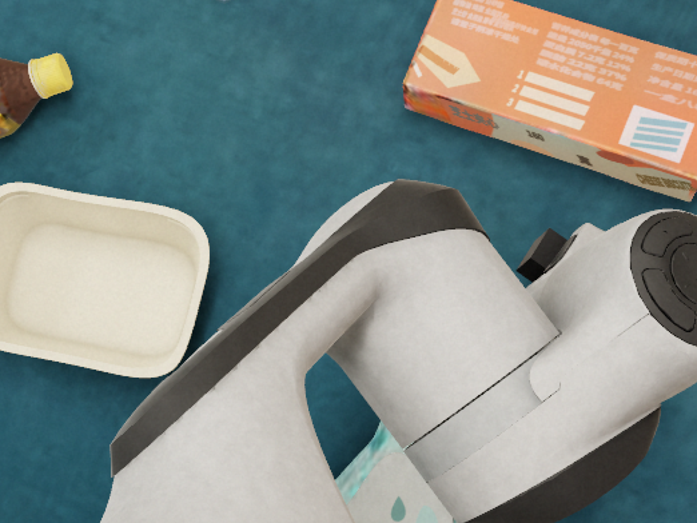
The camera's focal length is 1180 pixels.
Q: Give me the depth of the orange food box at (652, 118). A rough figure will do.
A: 0.85 m
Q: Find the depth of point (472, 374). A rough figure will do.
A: 0.53 m
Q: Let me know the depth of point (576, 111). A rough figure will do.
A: 0.86 m
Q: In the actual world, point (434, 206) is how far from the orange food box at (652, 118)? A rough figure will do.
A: 0.35 m
